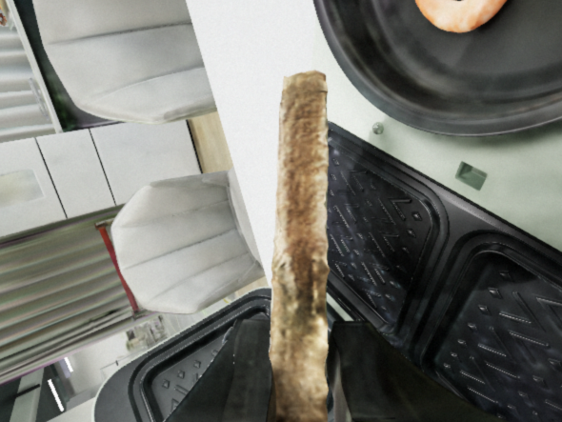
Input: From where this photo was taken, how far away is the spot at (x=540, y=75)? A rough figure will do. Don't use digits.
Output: thirteen centimetres
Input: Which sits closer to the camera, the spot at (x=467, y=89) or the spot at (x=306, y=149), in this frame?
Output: the spot at (x=306, y=149)
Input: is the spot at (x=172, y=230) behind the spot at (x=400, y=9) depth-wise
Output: yep
